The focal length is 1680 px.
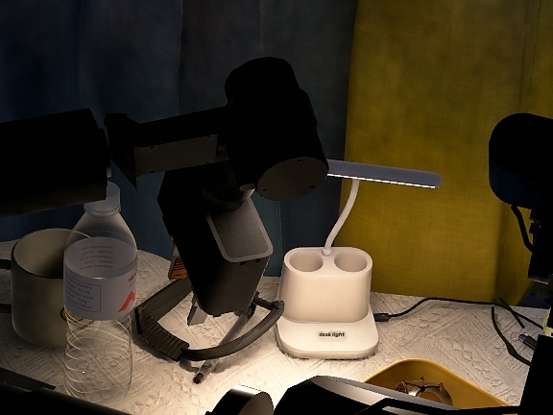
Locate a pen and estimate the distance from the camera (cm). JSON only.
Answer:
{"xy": [239, 322], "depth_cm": 168.4}

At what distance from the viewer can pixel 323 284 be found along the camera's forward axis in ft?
5.480

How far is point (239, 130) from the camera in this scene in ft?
4.234

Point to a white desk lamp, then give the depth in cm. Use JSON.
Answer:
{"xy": [338, 324], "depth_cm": 169.2}

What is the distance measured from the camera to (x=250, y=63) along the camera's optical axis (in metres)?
1.315

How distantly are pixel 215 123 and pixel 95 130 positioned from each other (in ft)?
0.310

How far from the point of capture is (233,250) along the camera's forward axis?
4.630 feet

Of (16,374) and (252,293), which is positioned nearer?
(252,293)

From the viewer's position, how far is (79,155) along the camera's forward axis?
1.249 metres

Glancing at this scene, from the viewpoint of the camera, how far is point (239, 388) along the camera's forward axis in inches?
39.90

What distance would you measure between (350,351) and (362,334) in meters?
0.029

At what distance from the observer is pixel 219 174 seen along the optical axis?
4.567ft

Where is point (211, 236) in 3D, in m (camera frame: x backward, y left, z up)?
(-1.420, 0.055, -0.025)

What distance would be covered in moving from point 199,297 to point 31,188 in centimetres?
26.7

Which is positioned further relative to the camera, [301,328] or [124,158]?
[301,328]

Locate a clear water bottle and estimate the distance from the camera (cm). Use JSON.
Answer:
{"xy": [98, 298], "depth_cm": 149.3}

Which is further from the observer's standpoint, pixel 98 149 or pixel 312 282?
pixel 312 282

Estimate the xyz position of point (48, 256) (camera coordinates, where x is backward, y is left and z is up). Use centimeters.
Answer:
(-167.5, 22.7, -4.9)

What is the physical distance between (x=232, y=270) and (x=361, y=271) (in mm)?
288

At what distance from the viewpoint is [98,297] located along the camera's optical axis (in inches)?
58.77
